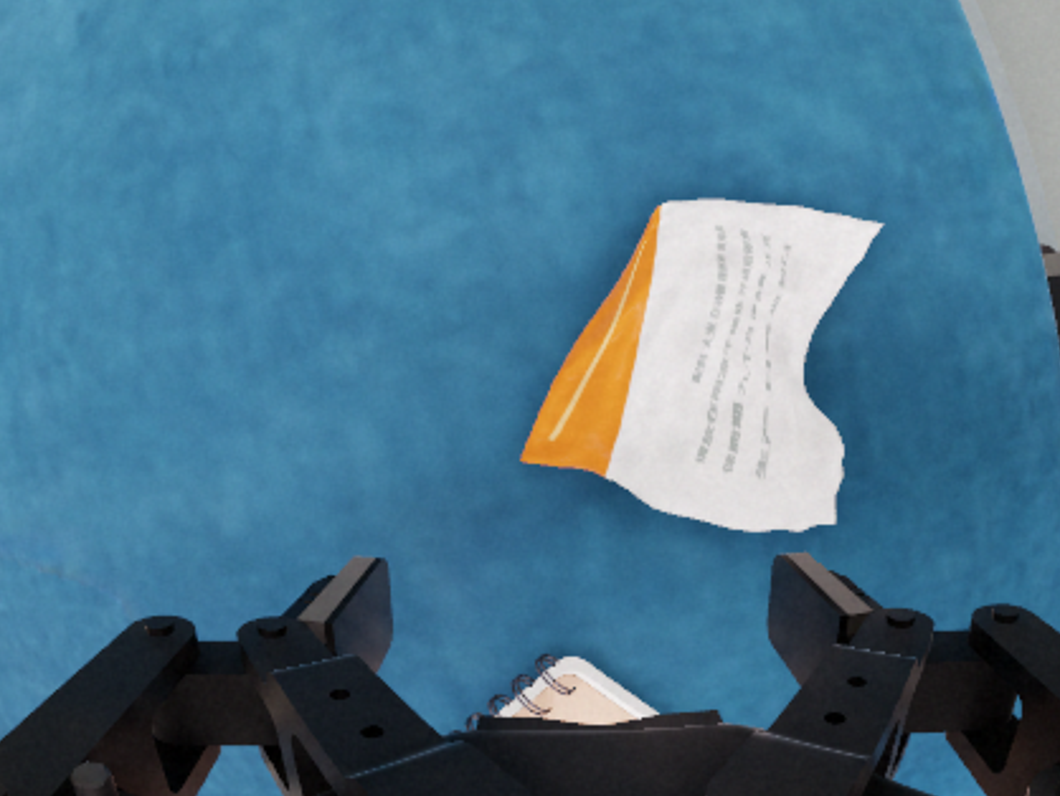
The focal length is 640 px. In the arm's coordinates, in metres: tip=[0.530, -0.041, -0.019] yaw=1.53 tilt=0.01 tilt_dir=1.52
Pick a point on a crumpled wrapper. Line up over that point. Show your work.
Crumpled wrapper: pixel (693, 406)
Going straight down, the gripper lands at: (572, 513)
Offset right in the picture ≈ 0.031 m
Offset up in the picture ≈ 0.039 m
Picture right, in the arm's axes = (cos(yaw), sin(yaw)) = (cos(1.53), sin(1.53)) = (0.041, 0.999)
Picture up, in the arm's axes = (-sin(yaw), cos(yaw)) = (-0.999, 0.041)
Move = offset right · picture right + offset up · picture up = 0.031 · (0.041, 0.999) + 0.039 · (-0.999, 0.041) = (-0.038, 0.033) m
Target = tip + move = (0.530, -0.041) + (-0.038, 0.033) = (0.492, -0.008) m
Distance to move = √((-0.038)² + 0.033²) = 0.050 m
Already lined up (within 0.02 m)? 0.050 ≥ 0.02, so no
